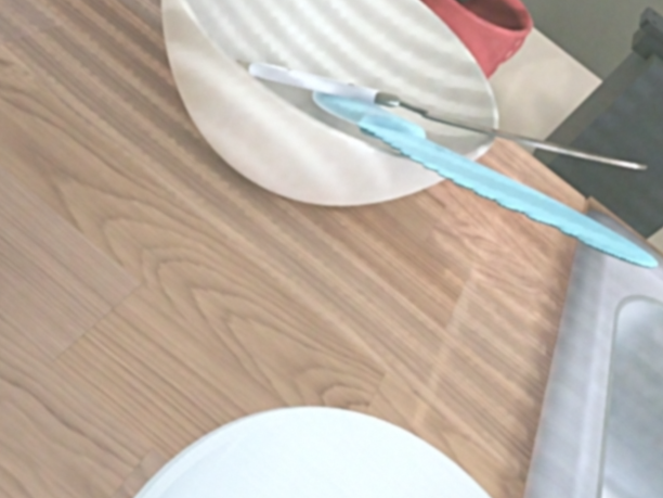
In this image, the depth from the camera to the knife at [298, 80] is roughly 355 millimeters.
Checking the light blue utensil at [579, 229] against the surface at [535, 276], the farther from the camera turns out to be the surface at [535, 276].
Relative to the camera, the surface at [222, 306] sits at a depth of 284 millimeters.
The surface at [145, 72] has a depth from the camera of 354 millimeters.
